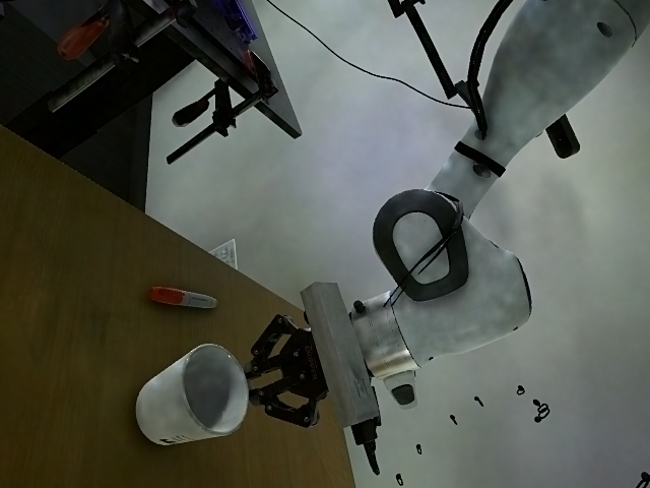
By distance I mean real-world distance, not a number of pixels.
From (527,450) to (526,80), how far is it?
2.019 feet

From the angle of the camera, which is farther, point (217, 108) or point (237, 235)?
point (237, 235)

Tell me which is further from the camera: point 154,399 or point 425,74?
point 425,74

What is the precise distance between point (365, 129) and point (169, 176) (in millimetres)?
842

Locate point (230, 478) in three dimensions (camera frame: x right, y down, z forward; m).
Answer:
(-0.122, 0.301, 0.560)

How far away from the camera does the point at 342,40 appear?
152.4 cm

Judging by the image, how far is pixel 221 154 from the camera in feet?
5.20

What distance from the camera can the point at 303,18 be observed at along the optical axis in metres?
1.72

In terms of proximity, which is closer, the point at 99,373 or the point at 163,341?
the point at 99,373

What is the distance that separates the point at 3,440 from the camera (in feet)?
1.17

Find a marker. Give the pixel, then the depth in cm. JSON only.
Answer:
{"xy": [191, 299], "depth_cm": 62.5}

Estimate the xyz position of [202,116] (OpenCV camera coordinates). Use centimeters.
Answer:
(-49.8, -51.9, 177.3)

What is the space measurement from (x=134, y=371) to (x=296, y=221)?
30.93 inches

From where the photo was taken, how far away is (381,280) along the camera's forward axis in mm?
1023

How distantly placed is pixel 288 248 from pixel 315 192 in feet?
0.60

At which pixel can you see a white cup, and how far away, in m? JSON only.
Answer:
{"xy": [166, 413], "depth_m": 0.434}

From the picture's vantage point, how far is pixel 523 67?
1.355 ft

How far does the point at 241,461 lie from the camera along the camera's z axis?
0.59 meters

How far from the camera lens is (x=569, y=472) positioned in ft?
2.29
